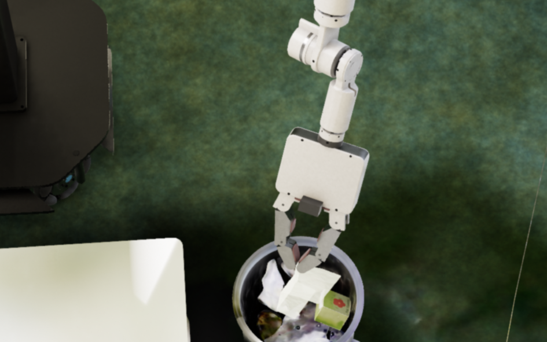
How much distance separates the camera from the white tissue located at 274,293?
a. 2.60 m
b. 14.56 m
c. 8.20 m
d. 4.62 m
d.
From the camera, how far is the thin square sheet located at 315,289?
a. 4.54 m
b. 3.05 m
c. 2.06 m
a.
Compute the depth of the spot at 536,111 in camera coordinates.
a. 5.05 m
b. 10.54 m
a.
